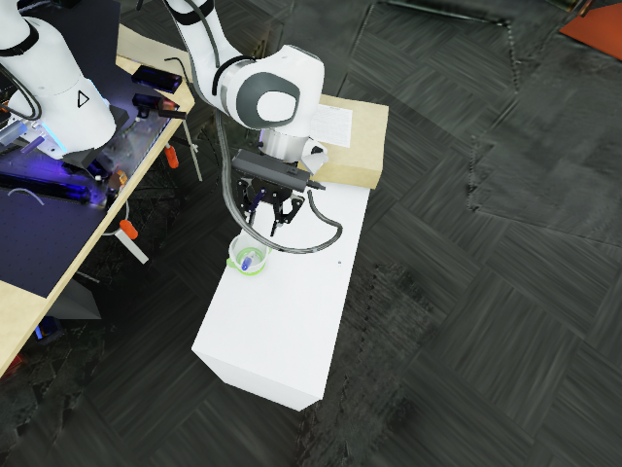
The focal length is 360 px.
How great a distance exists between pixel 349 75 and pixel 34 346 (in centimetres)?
208.0

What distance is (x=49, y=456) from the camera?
1192mm

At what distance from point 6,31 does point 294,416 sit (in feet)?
4.285

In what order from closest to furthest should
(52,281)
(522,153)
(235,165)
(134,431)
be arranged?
(235,165), (52,281), (134,431), (522,153)

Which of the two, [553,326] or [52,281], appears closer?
[52,281]

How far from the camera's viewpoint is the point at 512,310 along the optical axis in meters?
1.602

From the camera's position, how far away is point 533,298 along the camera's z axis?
5.384 feet

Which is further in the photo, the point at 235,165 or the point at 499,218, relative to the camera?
the point at 499,218

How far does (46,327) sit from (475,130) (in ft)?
7.505

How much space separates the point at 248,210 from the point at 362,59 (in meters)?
1.954

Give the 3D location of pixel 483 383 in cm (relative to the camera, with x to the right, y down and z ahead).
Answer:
(68.4, 59.5, 144.2)

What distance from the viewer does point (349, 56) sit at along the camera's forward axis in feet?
7.594

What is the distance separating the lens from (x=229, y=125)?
1943mm

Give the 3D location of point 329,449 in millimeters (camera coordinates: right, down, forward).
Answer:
(67, 764, 1282)

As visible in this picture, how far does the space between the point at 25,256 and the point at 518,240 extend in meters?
1.910

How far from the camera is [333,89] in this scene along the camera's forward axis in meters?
2.156

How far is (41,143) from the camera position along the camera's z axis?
0.779 meters

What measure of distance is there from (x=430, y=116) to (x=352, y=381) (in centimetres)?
155.3

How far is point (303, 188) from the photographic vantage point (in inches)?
23.63

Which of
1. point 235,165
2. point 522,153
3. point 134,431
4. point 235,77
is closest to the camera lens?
point 235,77

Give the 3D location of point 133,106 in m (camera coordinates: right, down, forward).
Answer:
(-0.481, -0.344, 0.979)

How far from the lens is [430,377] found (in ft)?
4.705

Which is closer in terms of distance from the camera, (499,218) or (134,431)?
(134,431)
